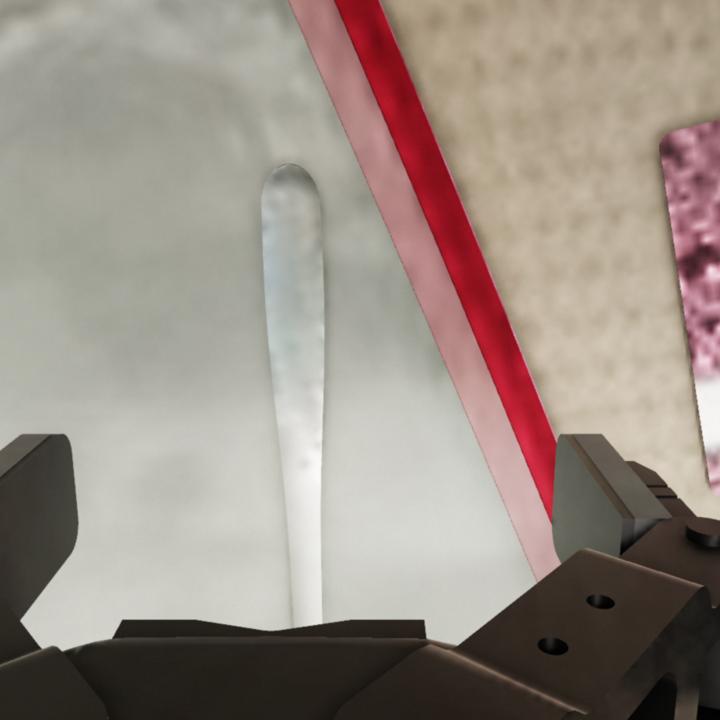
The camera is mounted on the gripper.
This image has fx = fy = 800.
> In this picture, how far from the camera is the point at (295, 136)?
170 millimeters
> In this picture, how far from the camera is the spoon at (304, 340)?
179 millimeters
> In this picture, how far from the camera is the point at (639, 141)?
172 millimeters
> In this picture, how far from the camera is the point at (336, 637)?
78 millimeters
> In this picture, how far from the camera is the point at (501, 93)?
170 millimeters
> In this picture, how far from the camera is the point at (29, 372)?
184 millimeters
